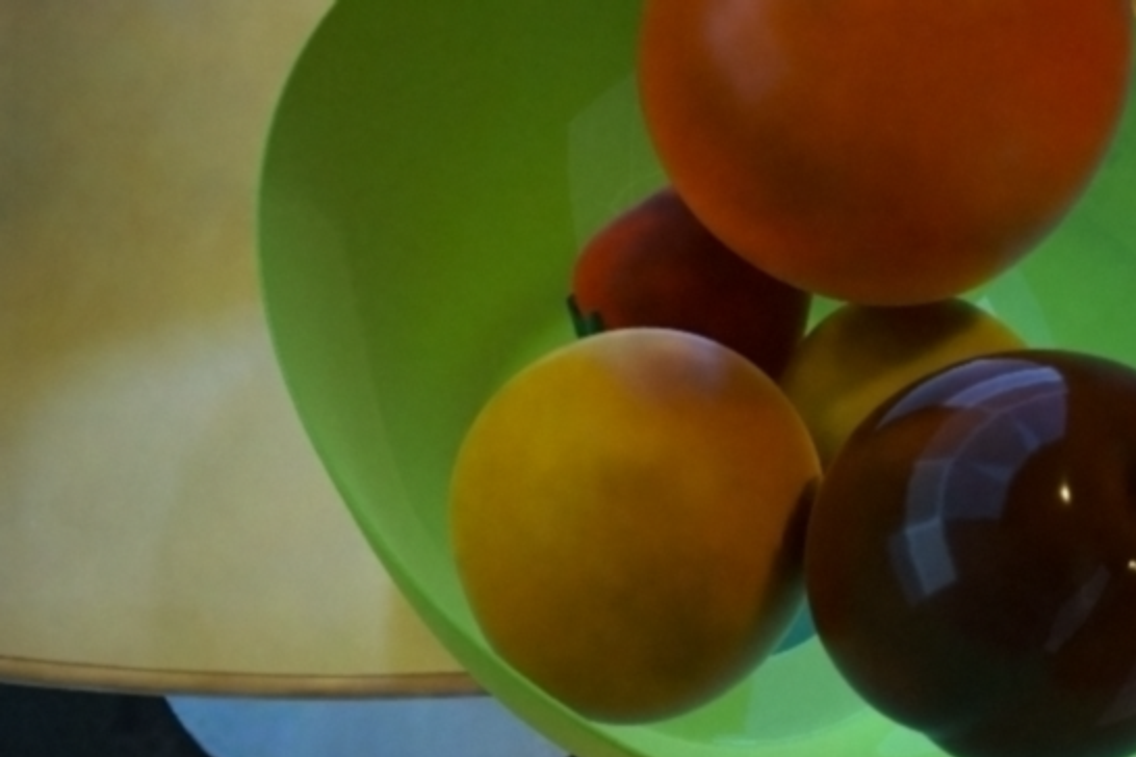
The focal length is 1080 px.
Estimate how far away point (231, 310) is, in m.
0.213
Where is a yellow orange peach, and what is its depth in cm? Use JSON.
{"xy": [598, 498], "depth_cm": 13.8}
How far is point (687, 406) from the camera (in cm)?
14.4
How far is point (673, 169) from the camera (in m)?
0.156
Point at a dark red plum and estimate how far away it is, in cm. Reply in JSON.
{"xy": [1068, 539], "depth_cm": 11.3}
